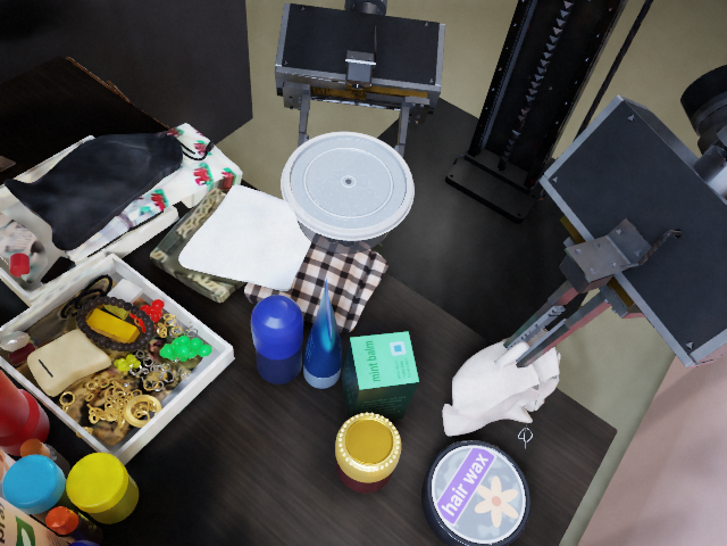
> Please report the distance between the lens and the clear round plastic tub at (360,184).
53.0 cm.
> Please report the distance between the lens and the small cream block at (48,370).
50.9 cm.
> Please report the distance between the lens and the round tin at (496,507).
48.4 cm.
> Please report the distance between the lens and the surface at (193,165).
64.7 cm.
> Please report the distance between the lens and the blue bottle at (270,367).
52.5 cm.
